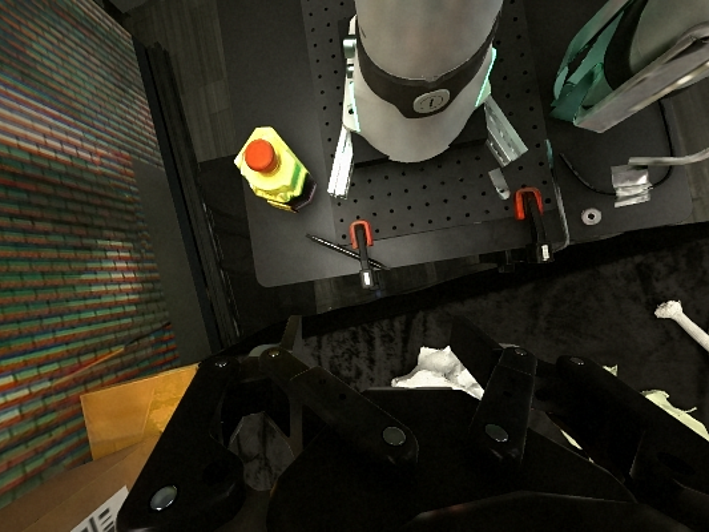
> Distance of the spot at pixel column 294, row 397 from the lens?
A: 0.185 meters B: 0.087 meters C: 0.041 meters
B
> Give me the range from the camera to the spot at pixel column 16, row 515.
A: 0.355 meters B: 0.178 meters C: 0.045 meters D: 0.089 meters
A
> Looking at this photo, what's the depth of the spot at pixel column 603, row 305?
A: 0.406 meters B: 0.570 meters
A
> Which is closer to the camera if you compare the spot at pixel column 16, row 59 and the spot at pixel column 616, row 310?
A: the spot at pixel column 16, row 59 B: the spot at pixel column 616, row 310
B
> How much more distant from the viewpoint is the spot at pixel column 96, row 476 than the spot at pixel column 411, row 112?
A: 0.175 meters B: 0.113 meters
B
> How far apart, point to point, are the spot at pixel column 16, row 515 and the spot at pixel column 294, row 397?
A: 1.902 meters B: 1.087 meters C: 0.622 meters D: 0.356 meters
C
